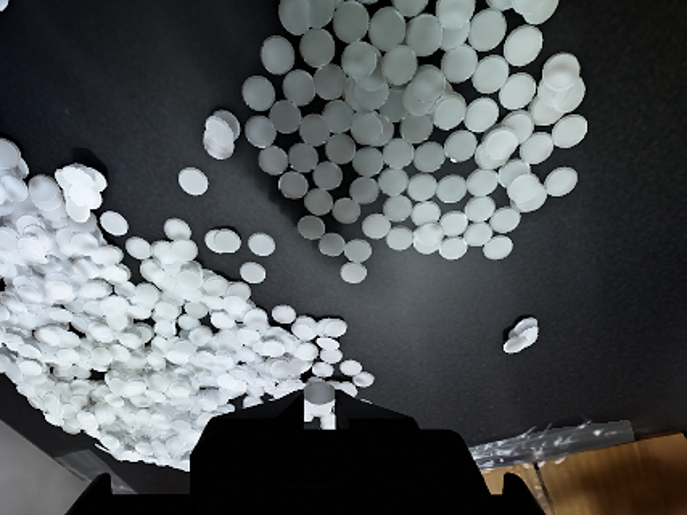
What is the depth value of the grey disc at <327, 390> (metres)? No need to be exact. Roughly 0.18 metres.
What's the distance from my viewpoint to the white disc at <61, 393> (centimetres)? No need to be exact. Depth: 31 centimetres.
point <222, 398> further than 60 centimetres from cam No
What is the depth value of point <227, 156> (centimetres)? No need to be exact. Estimated at 21 centimetres.
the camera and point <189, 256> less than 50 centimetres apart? Yes
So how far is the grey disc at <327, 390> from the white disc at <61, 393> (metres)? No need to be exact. Somewhere around 0.25 metres.
